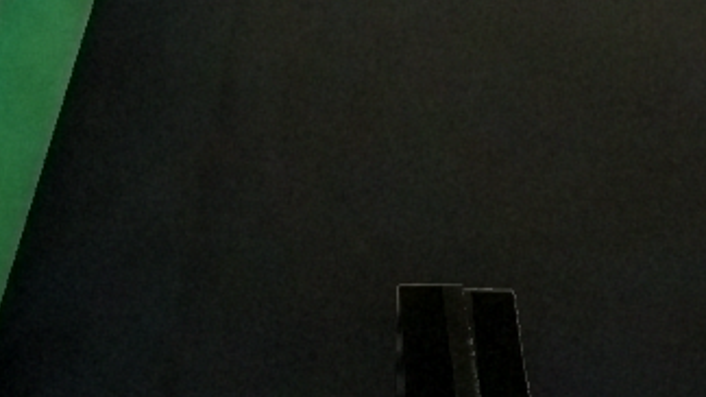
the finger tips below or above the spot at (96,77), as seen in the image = below
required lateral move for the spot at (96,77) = left
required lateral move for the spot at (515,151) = right
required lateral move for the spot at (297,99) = left
